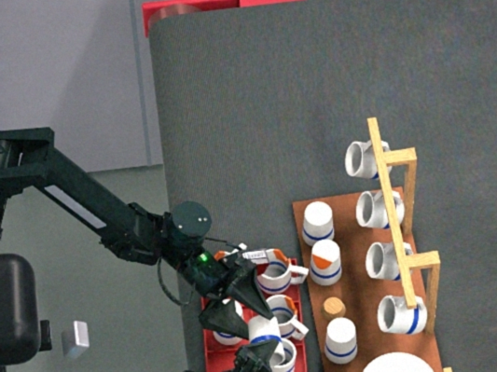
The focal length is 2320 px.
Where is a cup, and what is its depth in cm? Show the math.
Location: (393, 316)
Edge pixels: (377, 315), (426, 315)
Span in the image = 426 − 377 = 49 px
Physical span ≈ 7.7 cm
Distance from the camera = focal length × physical span ÷ span in the image = 2320 × 7.7 ÷ 49 = 364.6 cm
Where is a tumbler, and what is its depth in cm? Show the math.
Location: (325, 261)
Edge pixels: (310, 262), (340, 262)
Span in the image = 340 − 310 = 30 px
Physical span ≈ 4.8 cm
Distance from the camera = focal length × physical span ÷ span in the image = 2320 × 4.8 ÷ 30 = 371.2 cm
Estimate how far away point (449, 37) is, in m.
4.03
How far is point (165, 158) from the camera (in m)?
3.94
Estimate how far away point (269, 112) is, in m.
3.95
